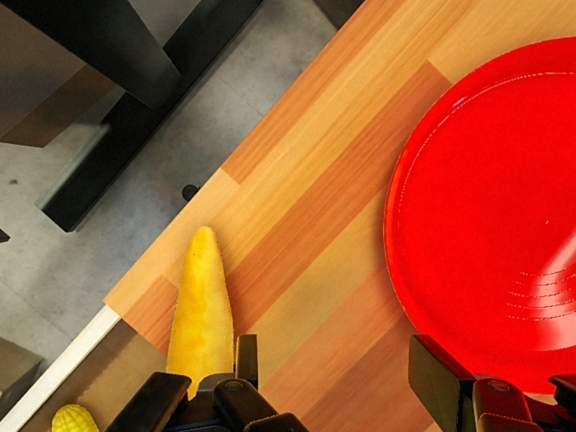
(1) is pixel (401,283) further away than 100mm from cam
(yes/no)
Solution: Yes
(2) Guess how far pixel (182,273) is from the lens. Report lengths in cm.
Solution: I'd estimate 21.1cm.
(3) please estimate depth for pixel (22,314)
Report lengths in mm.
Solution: 770mm.
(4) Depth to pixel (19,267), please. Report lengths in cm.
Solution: 76.1cm, roughly.
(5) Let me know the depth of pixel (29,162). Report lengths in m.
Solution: Looks like 0.745m.
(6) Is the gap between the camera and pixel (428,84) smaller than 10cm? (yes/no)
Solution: No
